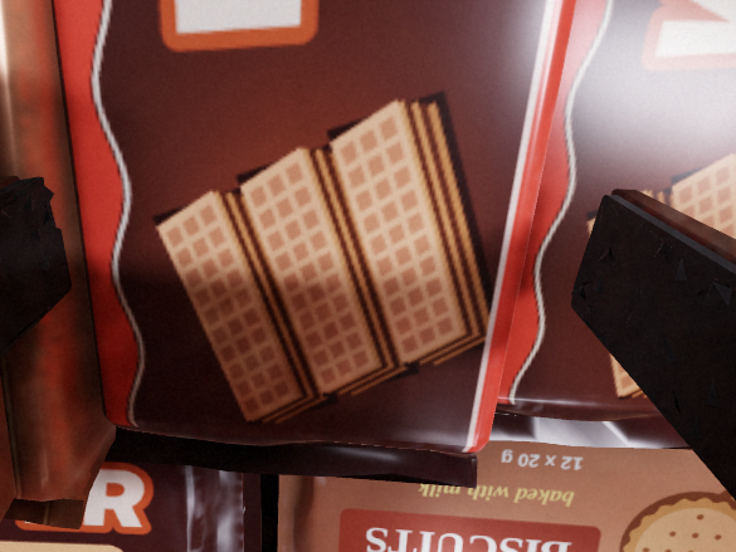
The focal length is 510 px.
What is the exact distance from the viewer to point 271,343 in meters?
0.099

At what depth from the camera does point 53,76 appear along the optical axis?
8.2 centimetres

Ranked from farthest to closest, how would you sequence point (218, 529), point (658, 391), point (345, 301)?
1. point (218, 529)
2. point (345, 301)
3. point (658, 391)

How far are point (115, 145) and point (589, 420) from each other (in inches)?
5.01

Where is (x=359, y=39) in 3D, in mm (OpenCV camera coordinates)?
(-2, -38, 82)

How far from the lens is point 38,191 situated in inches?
3.14

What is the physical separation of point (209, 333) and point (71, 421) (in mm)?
34

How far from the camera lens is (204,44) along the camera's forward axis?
3.21 inches

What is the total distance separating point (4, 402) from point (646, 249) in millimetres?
112

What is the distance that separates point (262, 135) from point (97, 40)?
0.030 meters

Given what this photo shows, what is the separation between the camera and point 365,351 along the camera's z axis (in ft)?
0.329

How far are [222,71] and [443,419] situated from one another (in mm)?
78

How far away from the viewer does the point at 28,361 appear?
0.284 feet

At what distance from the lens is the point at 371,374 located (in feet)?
0.334

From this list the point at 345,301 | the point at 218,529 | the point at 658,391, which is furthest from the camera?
the point at 218,529

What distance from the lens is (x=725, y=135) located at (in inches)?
4.30

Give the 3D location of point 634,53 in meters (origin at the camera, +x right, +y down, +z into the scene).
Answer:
(0.051, -0.042, 0.103)

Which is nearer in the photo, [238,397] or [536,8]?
[536,8]

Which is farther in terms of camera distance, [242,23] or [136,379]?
[136,379]

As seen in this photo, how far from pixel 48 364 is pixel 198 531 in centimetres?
8.1

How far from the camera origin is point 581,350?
4.79 inches

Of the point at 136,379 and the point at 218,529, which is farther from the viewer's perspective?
the point at 218,529

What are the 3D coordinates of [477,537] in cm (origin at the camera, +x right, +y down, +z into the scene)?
(3.5, 8.5, 16.4)
